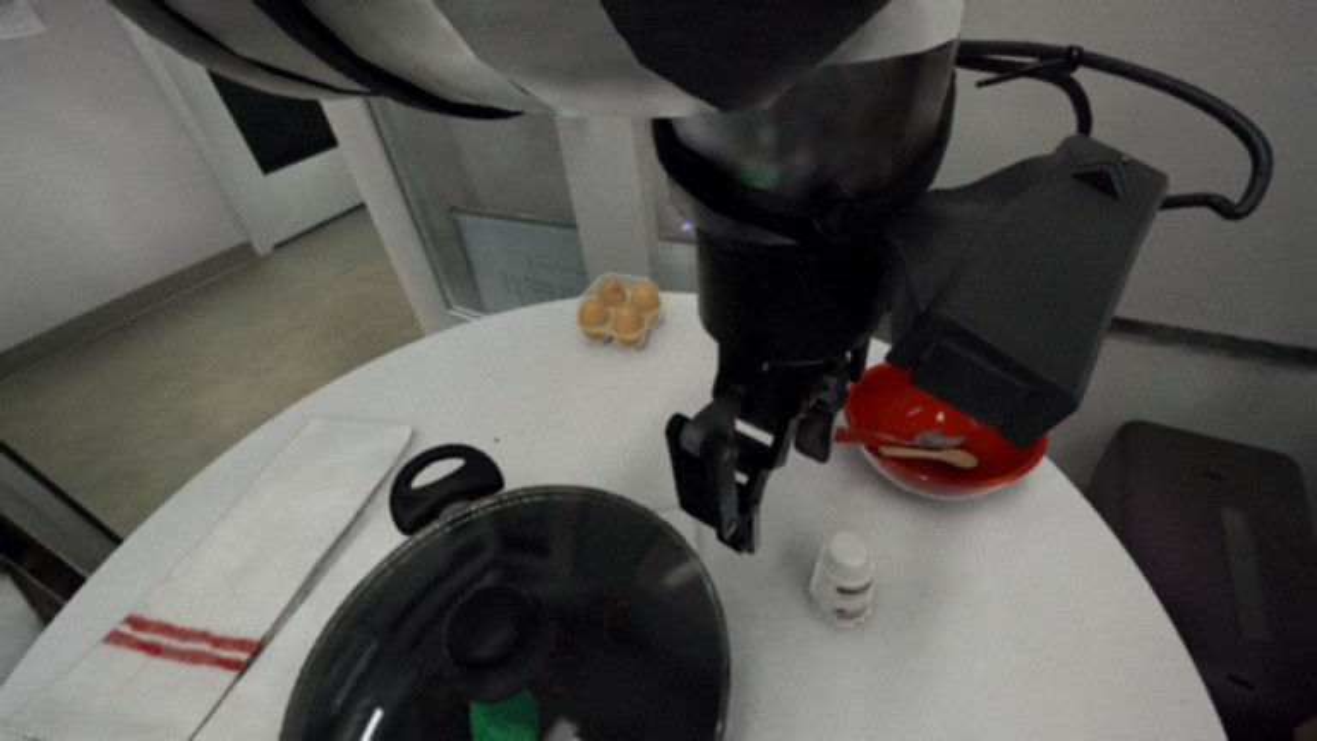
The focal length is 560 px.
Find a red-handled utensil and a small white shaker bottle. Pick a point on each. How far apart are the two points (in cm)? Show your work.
Red-handled utensil: pixel (859, 436), depth ≈ 44.8 cm
Small white shaker bottle: pixel (849, 597), depth ≈ 39.3 cm
Offset in the image plane ≈ 11.0 cm
Depth offset = 44.8 - 39.3 = 5.5 cm
Total distance = sqrt(offset in the image plane^2 + depth offset^2) = sqrt(11.0^2 + 5.5^2) = 12.3 cm
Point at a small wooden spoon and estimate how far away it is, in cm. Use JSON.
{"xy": [956, 458], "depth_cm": 50.2}
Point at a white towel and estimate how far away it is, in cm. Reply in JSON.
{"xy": [215, 608], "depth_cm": 47.8}
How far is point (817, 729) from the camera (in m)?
0.366
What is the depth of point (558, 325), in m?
0.770
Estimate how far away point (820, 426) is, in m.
0.304
